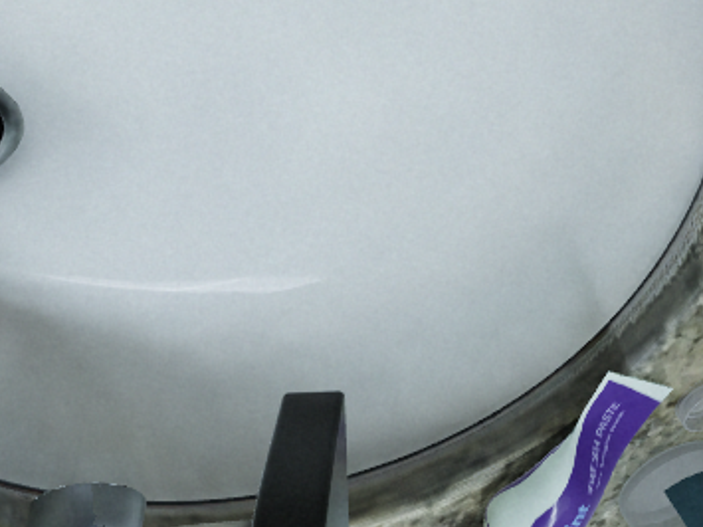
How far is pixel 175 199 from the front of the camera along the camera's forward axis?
623mm

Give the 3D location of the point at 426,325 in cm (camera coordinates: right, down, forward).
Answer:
(3.7, 3.1, 65.1)

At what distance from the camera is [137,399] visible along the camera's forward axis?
61.6 cm

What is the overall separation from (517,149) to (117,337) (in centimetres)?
21.2

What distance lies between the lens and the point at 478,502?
24.25 inches

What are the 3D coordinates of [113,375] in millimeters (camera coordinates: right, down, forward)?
(-111, 52, 621)

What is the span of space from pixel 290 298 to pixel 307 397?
0.507 metres

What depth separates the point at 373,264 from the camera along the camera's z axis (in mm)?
652

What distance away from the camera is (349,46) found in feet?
1.930

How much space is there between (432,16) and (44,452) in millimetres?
251

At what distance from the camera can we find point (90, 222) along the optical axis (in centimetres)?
61.8

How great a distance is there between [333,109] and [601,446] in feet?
0.645

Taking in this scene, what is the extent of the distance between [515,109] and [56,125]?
8.21 inches

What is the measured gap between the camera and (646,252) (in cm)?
58.9

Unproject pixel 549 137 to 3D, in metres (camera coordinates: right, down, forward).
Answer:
(0.092, -0.059, 0.607)

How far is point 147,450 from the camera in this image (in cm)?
59.5

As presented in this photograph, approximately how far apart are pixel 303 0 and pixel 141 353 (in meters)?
0.190

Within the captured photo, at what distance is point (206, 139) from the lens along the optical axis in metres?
0.608
